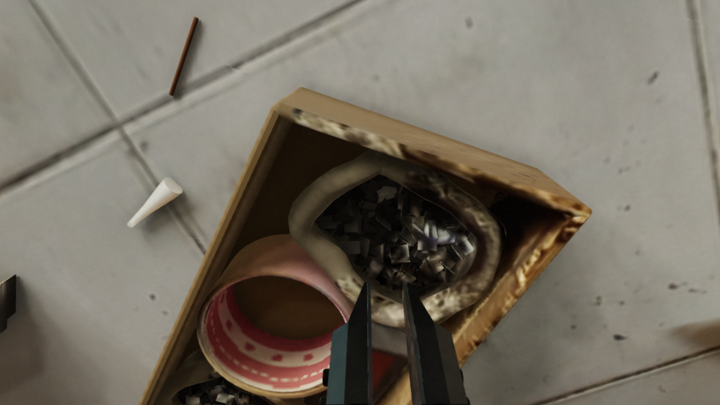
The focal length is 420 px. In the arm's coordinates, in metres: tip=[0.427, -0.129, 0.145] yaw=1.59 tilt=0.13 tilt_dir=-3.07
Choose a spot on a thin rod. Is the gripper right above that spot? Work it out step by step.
Thin rod: pixel (172, 92)
Where the gripper would land: (382, 227)
Gap right in the picture: about -0.113 m
Gap up in the picture: about 0.065 m
Picture right, in the arm's axes = (cos(yaw), sin(yaw)) = (cos(1.59), sin(1.59)) = (-0.019, 1.000)
Picture up, in the arm's axes = (-sin(yaw), cos(yaw)) = (-1.000, -0.019)
Move = gap right * picture right + gap up * picture up = -0.113 * (-0.019, 1.000) + 0.065 * (-1.000, -0.019) = (-0.063, -0.114) m
New position = tip + move = (0.427, -0.129) + (-0.063, -0.114) = (0.364, -0.243) m
Length of the move = sqrt((-0.063)^2 + (-0.114)^2) = 0.130 m
Lined up (within 0.02 m)? 0.130 >= 0.02, so no
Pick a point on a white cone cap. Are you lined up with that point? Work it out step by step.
White cone cap: pixel (166, 188)
Where the gripper would land: (382, 227)
Gap right in the picture: about -0.123 m
Gap up in the picture: about 0.013 m
Picture right, in the arm's axes = (cos(yaw), sin(yaw)) = (cos(1.59), sin(1.59)) = (-0.019, 1.000)
Picture up, in the arm's axes = (-sin(yaw), cos(yaw)) = (-1.000, -0.019)
Move = gap right * picture right + gap up * picture up = -0.123 * (-0.019, 1.000) + 0.013 * (-1.000, -0.019) = (-0.011, -0.123) m
New position = tip + move = (0.427, -0.129) + (-0.011, -0.123) = (0.416, -0.252) m
Length of the move = sqrt((-0.011)^2 + (-0.123)^2) = 0.123 m
Lined up (within 0.02 m)? 0.123 >= 0.02, so no
